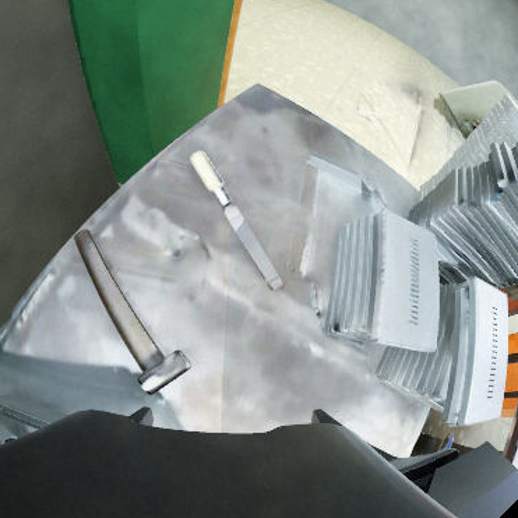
Query: For alignment with the file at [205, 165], would you move the gripper left or right?
Result: left
Query: From the fingertips, how far forward (along the gripper axis) is the hammer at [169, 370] in cm?
Result: about 13.8 centimeters
Query: How far am I from the grey vented panel at [483, 408], measured at the fingertips in cm?
Result: about 29.7 centimeters
